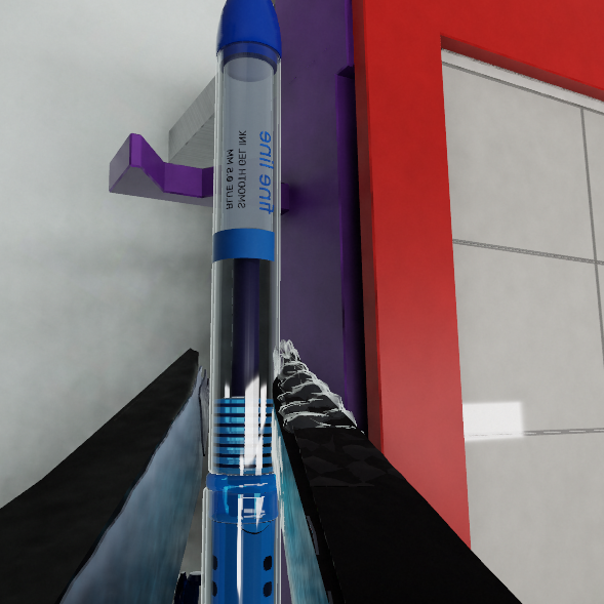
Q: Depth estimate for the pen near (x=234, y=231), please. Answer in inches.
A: 4.0 in.
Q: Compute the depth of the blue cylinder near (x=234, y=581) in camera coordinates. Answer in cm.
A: 9.3 cm.
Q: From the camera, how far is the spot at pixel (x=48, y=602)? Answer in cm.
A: 5.6 cm.
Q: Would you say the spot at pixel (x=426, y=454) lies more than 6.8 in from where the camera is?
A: No.
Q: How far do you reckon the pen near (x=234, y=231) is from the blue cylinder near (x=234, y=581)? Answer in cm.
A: 5.2 cm.
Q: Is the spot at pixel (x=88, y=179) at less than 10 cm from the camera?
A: No.
